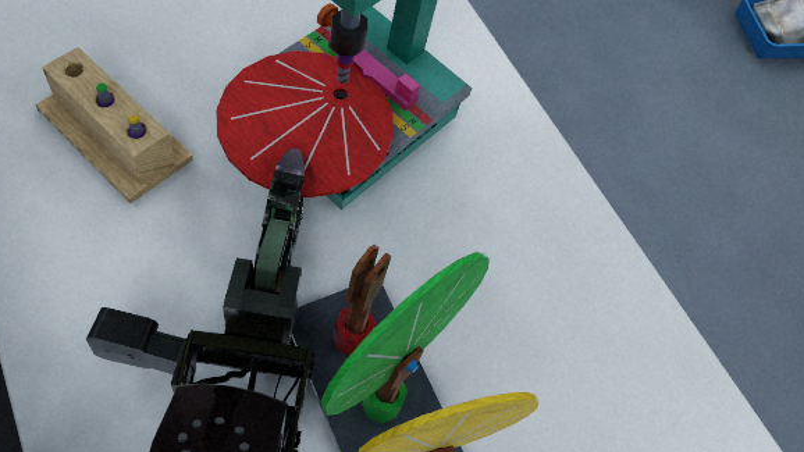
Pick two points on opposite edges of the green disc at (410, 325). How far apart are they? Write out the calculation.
Physical size ≈ 14.6 cm
Endpoints: (324, 412), (484, 253)
Size in pixels = √((484 - 324)² + (412 - 253)²) = 226 px
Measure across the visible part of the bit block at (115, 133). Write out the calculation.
Physical size ≈ 15.8 cm
Endpoints: (45, 63), (162, 180)
Size in pixels = √((162 - 45)² + (180 - 63)²) = 165 px
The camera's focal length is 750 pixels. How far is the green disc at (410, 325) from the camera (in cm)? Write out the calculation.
Distance = focal length × physical size / size in pixels = 750 × 14.6 / 226 = 48.5 cm
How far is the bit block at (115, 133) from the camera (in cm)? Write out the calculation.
Distance = focal length × physical size / size in pixels = 750 × 15.8 / 165 = 71.8 cm
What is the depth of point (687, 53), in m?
2.111
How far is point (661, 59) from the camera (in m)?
2.081
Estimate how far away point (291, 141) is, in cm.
71.9
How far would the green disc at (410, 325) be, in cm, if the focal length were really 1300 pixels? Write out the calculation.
Distance = focal length × physical size / size in pixels = 1300 × 14.6 / 226 = 84.0 cm
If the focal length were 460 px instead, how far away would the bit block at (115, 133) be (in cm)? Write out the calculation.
Distance = focal length × physical size / size in pixels = 460 × 15.8 / 165 = 44.0 cm
